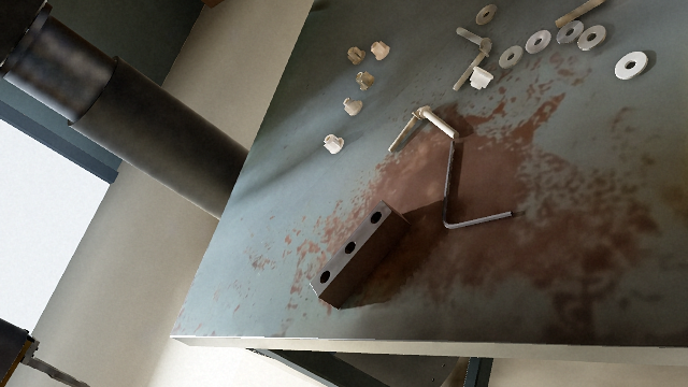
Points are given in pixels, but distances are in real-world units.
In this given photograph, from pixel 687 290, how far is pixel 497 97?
0.31m

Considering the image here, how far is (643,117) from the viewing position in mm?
562

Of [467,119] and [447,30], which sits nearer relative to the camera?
[467,119]

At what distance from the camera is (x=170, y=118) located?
1.27 meters

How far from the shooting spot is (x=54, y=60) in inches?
45.34

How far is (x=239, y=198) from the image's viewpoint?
1018 mm

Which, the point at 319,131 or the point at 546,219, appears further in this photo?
the point at 319,131

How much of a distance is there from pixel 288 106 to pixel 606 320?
2.232 feet

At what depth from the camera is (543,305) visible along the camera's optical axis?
53.4 cm

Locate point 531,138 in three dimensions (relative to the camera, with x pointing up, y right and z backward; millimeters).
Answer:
(53, 179, -643)

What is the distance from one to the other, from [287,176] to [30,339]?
0.38 m

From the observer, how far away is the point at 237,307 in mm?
857

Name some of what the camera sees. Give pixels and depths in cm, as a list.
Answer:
- metal block [354,270]: 69.5 cm

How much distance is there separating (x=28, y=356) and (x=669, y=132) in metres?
0.68

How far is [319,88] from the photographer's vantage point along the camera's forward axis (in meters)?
1.02

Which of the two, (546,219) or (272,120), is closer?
(546,219)

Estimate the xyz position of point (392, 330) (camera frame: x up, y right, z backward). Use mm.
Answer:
(-130, 46, -638)

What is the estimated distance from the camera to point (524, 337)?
531mm
